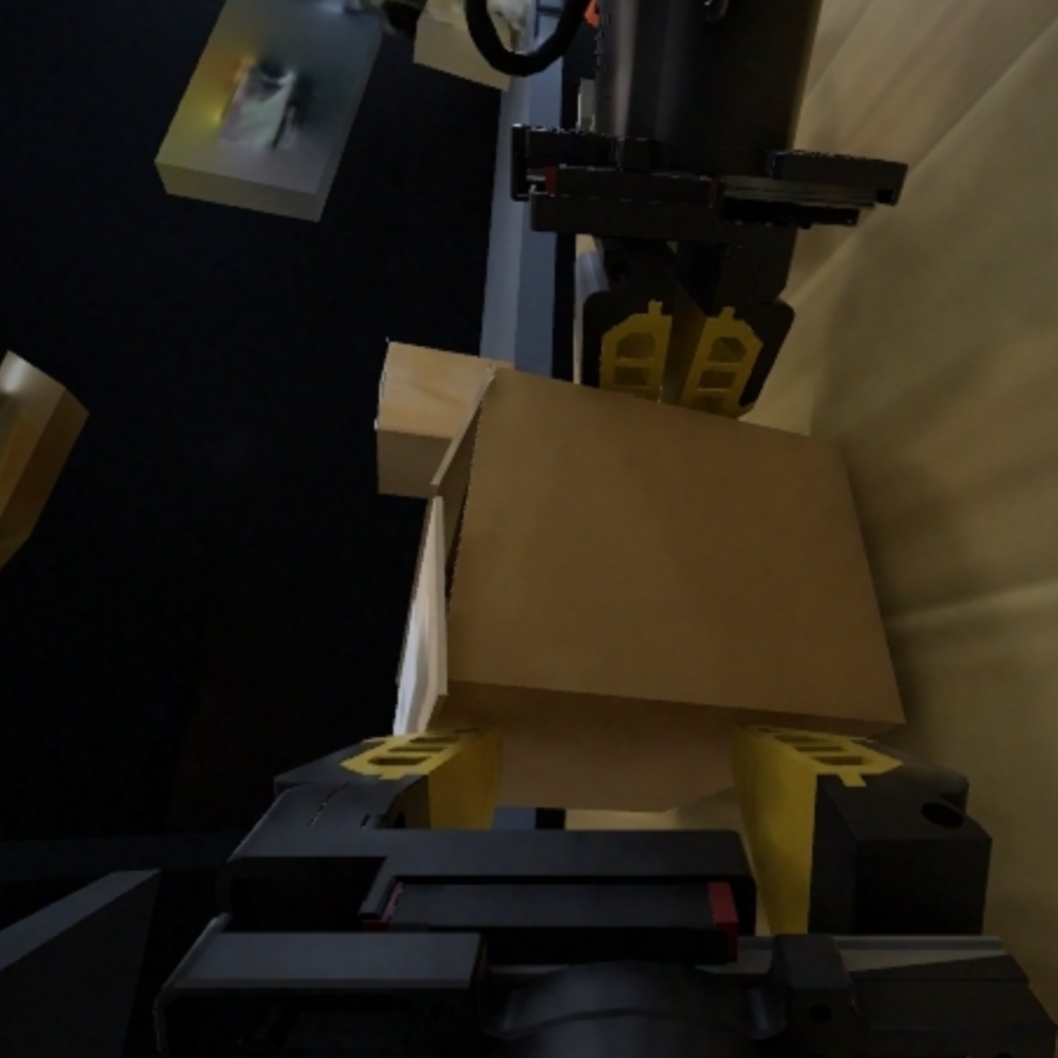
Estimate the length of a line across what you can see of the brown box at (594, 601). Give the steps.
Real span ≈ 13.0 cm
Edges: (416, 570), (889, 654)
Apparent span = √((889 - 416)² + (654 - 570)²) = 480 px
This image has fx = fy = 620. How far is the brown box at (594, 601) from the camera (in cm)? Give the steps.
Distance from the camera = focal length · real span / apparent span = 620 · 13.0 / 480 = 16.8 cm
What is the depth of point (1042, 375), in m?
0.147
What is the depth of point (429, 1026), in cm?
6.6
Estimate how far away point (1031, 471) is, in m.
0.147
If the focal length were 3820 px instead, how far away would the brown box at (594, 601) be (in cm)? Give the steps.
Distance from the camera = focal length · real span / apparent span = 3820 · 13.0 / 480 = 103.5 cm
